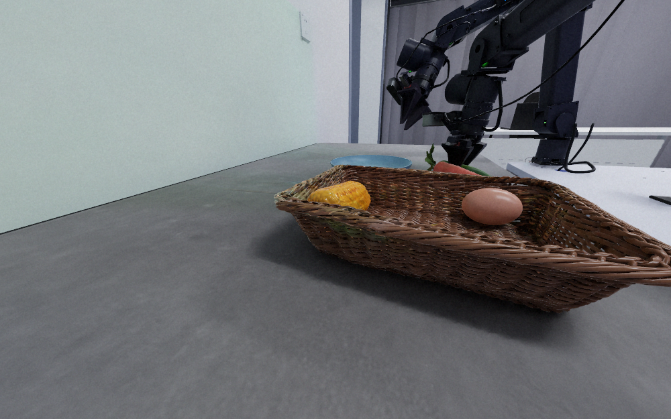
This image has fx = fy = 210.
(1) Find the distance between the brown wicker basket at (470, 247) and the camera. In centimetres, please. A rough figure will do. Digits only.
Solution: 13
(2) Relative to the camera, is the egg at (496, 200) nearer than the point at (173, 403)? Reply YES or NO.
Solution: NO
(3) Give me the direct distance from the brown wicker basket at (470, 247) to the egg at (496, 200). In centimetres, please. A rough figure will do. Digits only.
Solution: 14
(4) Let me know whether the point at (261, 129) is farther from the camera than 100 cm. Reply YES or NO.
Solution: NO
